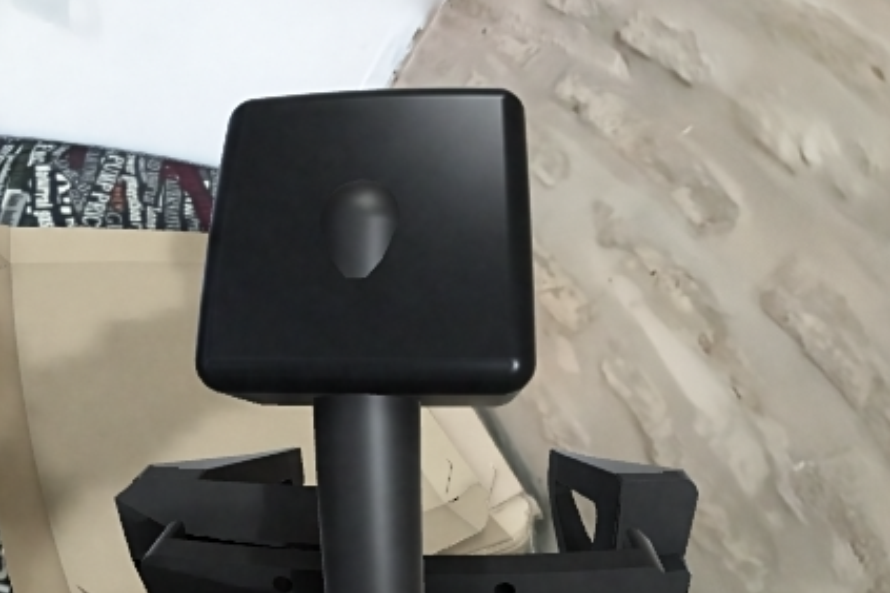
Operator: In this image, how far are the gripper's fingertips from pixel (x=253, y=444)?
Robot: 276 millimeters
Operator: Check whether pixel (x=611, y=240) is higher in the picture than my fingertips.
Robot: yes
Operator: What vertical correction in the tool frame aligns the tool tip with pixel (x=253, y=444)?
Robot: down by 96 millimeters
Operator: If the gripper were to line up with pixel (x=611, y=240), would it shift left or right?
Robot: right
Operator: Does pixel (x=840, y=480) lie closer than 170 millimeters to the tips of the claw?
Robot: no
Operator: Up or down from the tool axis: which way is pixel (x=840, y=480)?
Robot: down
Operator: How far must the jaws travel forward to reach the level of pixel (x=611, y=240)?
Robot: 348 millimeters
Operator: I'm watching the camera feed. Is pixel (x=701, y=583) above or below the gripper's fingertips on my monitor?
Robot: below
